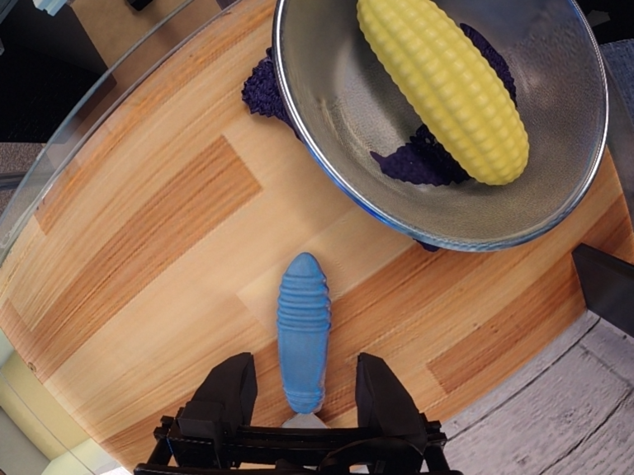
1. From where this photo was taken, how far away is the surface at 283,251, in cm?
around 14.2 cm
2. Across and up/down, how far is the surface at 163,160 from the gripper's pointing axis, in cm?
6.3 cm to the left; 9.3 cm up
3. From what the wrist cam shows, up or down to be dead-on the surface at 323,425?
down
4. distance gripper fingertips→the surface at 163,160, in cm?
around 11.3 cm
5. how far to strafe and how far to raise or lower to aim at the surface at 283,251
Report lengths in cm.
0.9 cm to the left; 5.1 cm up
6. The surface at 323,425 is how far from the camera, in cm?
around 15.5 cm
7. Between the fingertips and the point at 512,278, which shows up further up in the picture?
the point at 512,278
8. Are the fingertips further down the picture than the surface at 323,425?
no
